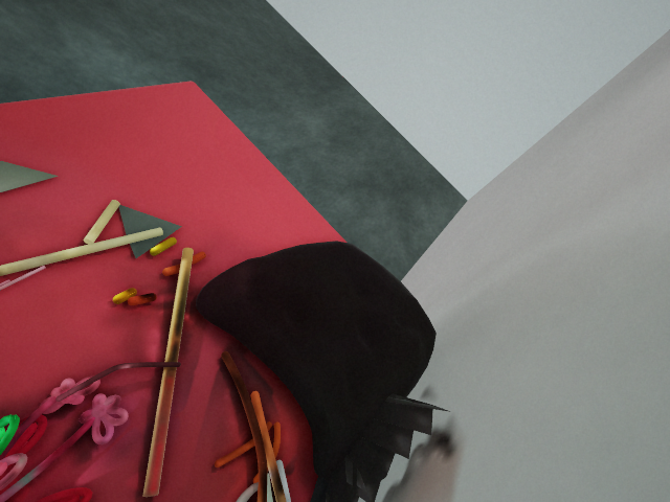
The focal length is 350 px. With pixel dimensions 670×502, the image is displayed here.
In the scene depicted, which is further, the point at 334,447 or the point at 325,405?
the point at 325,405

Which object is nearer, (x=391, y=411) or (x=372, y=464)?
(x=372, y=464)

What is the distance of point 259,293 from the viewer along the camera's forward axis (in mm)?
417

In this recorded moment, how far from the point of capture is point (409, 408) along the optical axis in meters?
0.39

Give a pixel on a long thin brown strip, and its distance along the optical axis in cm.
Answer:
[248, 411], 36.4 cm

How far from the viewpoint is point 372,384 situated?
43.8 centimetres

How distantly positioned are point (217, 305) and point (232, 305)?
18mm

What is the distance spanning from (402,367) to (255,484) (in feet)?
0.72

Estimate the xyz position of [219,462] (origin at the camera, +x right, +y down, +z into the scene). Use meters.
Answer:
(-0.111, 0.203, 0.333)

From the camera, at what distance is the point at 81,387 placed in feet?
0.99

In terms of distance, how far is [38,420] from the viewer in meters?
0.28

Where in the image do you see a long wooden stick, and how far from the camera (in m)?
(169, 378), 0.342 m

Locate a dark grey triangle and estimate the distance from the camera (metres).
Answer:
(138, 221), 0.429 metres

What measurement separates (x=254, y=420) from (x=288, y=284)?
0.16 metres

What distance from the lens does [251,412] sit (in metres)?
0.36

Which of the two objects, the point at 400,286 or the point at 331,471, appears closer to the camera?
the point at 331,471

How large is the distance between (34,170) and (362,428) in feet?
1.58

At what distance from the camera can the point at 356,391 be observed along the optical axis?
42.6cm

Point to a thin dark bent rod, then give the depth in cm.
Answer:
(106, 372), 31.2 cm

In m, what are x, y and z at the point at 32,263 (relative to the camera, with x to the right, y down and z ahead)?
(-0.301, 0.012, 0.345)

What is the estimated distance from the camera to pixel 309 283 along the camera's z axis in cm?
46.1
